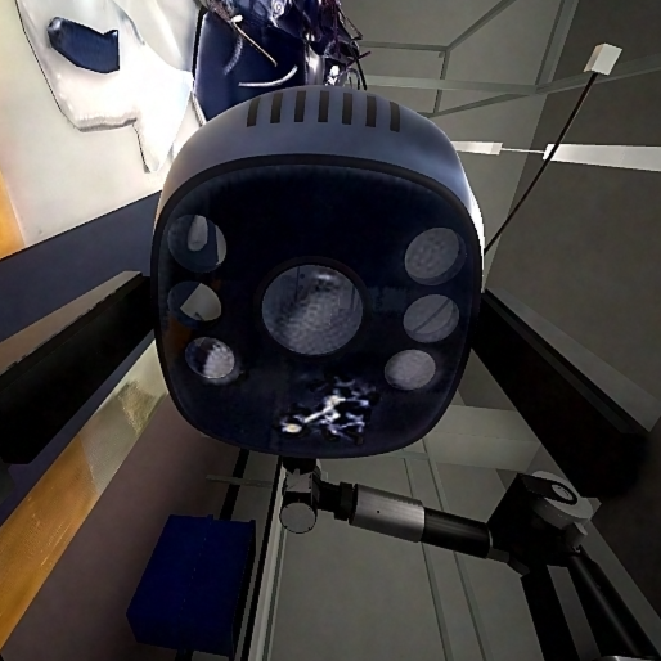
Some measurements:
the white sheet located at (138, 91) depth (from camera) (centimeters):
19.9
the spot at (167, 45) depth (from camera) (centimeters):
23.4
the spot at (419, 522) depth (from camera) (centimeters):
58.3
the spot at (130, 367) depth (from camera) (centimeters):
22.3
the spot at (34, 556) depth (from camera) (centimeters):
15.9
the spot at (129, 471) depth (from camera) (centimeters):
163.2
